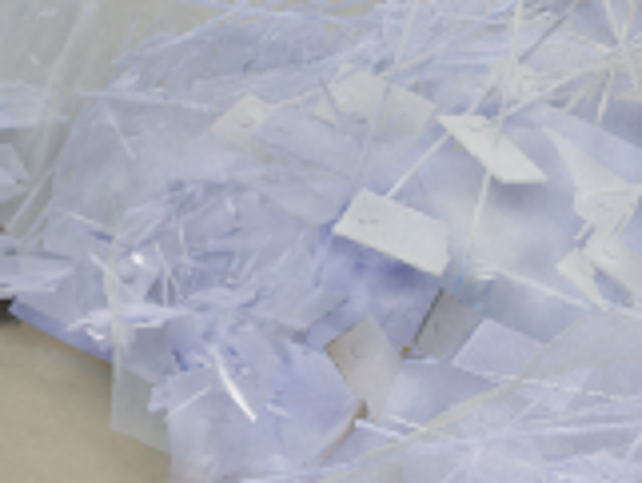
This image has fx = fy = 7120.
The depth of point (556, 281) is 7.5 feet.
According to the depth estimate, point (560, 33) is 7.8 feet from the camera.
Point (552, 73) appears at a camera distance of 7.7 feet.
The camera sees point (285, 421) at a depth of 7.5 feet.
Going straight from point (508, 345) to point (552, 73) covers 0.7 feet.
